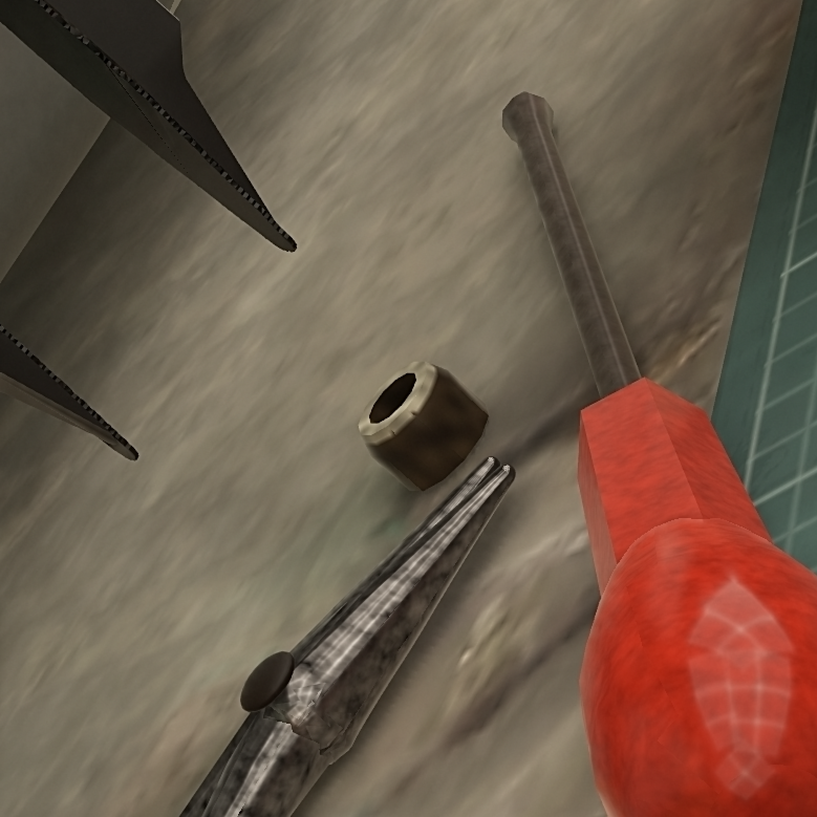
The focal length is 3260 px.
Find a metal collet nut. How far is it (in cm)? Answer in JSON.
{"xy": [406, 420], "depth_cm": 52.8}
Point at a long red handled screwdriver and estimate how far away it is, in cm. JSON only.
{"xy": [760, 645], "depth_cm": 35.5}
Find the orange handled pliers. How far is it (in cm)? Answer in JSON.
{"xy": [276, 766], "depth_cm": 47.8}
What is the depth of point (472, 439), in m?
0.531
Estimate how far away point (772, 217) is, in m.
0.497
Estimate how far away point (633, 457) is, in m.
0.426
